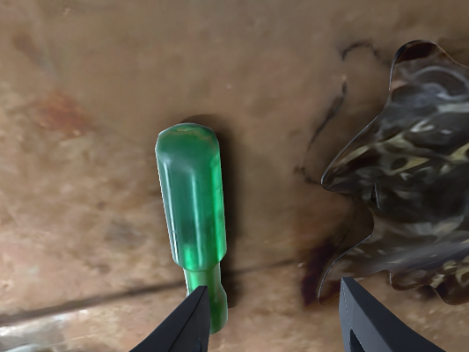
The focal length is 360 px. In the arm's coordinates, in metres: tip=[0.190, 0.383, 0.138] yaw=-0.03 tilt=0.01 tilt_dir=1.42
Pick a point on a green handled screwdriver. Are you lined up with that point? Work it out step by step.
Green handled screwdriver: pixel (203, 201)
Where the gripper would land: (272, 212)
Offset right in the picture ≈ -0.027 m
Offset up in the picture ≈ 0.017 m
Picture right, in the arm's axes = (cos(yaw), sin(yaw)) = (cos(-0.03), sin(-0.03)) = (1.000, -0.030)
Picture up, in the arm's axes = (-sin(yaw), cos(yaw)) = (0.030, 1.000)
Move = offset right × picture right + offset up × picture up = -0.027 × (1.000, -0.030) + 0.017 × (0.030, 1.000) = (-0.026, 0.018) m
New position = tip + move = (0.190, 0.383) + (-0.026, 0.018) = (0.164, 0.401) m
Length of the move = √((-0.026)² + 0.018²) = 0.032 m
Lined up (within 0.02 m)? 0.032 ≥ 0.02, so no
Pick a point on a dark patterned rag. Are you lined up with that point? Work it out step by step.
Dark patterned rag: pixel (433, 196)
Where the gripper would land: (272, 212)
Offset right in the picture ≈ 0.057 m
Offset up in the picture ≈ 0.021 m
Picture right, in the arm's axes = (cos(yaw), sin(yaw)) = (cos(-0.03), sin(-0.03)) = (1.000, -0.030)
Picture up, in the arm's axes = (-sin(yaw), cos(yaw)) = (0.030, 1.000)
Move = offset right × picture right + offset up × picture up = 0.057 × (1.000, -0.030) + 0.021 × (0.030, 1.000) = (0.058, 0.019) m
New position = tip + move = (0.190, 0.383) + (0.058, 0.019) = (0.248, 0.402) m
Length of the move = √(0.058² + 0.019²) = 0.061 m
Lined up (within 0.02 m)? 0.061 ≥ 0.02, so no
